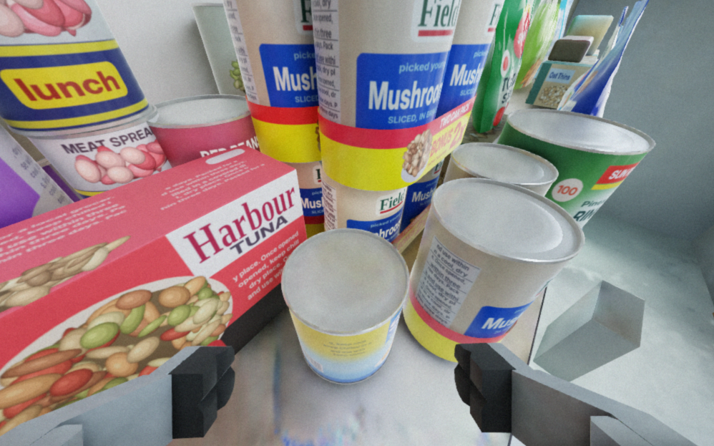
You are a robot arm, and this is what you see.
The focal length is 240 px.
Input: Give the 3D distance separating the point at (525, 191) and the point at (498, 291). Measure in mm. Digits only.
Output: 73
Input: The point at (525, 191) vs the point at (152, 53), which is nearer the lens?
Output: point at (525, 191)
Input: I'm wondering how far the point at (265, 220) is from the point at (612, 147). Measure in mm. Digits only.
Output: 264
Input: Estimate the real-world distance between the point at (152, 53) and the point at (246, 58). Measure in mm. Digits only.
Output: 194
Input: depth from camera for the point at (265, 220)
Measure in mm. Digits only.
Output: 143
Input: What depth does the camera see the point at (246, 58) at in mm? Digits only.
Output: 140
